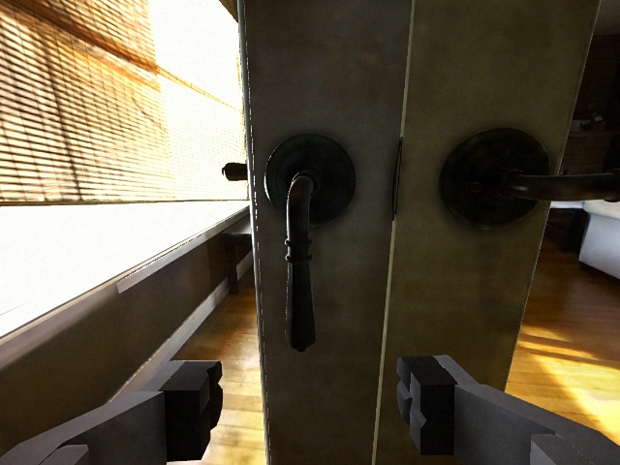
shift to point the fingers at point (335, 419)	1.1 inches right; 5.8 inches down
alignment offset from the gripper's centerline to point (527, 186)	4.6 inches right; 2.7 inches up
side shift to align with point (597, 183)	5.4 inches right
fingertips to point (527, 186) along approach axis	2.5 inches
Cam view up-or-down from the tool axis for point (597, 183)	Up
